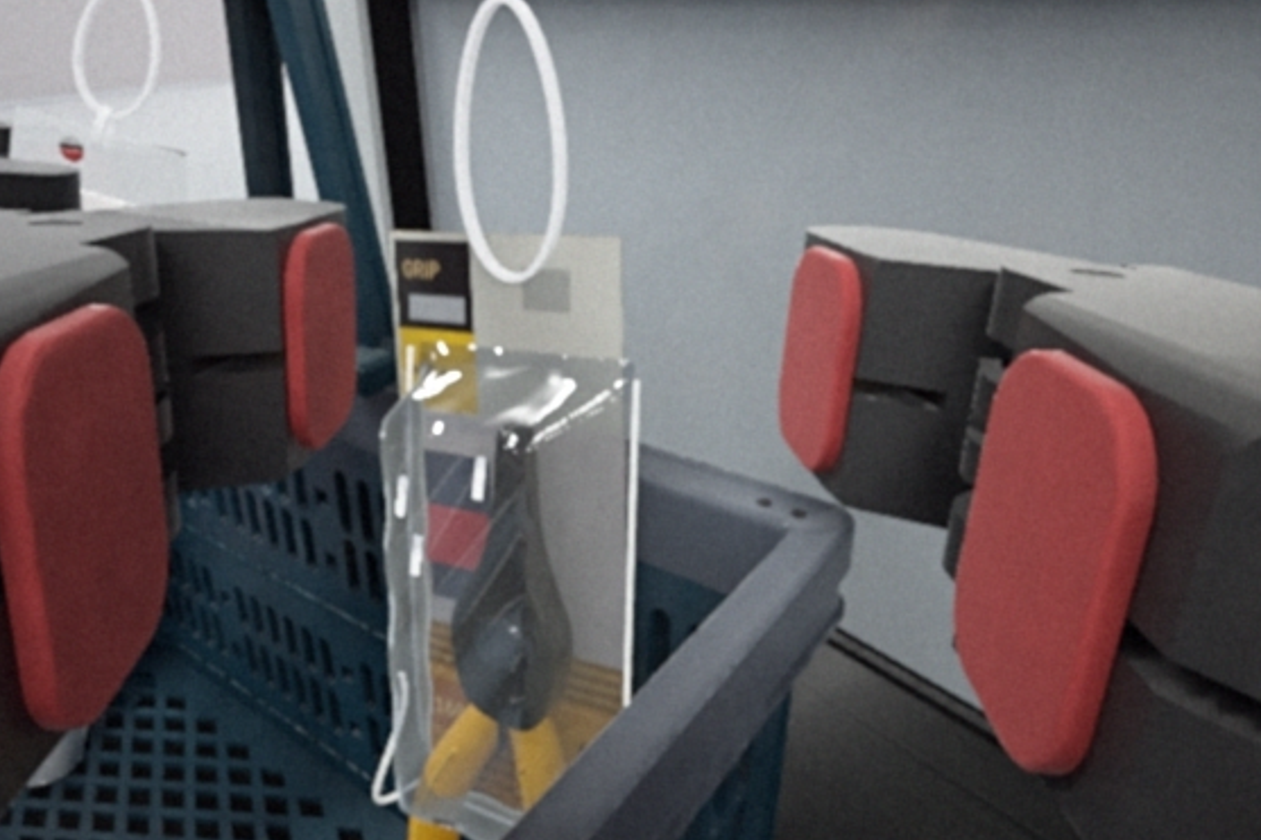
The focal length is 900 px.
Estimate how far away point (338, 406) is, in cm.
15.3
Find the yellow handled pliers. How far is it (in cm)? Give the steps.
Position in the image: (476, 576)
Edge pixels: (380, 451), (635, 456)
Size in pixels = √((635 − 380)² + (456 − 451)²) = 255 px
Actual size ≈ 4.7 cm
Distance = focal length × actual size / size in pixels = 900 × 4.7 / 255 = 16.6 cm
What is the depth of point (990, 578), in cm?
8.7
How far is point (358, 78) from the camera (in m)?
0.52
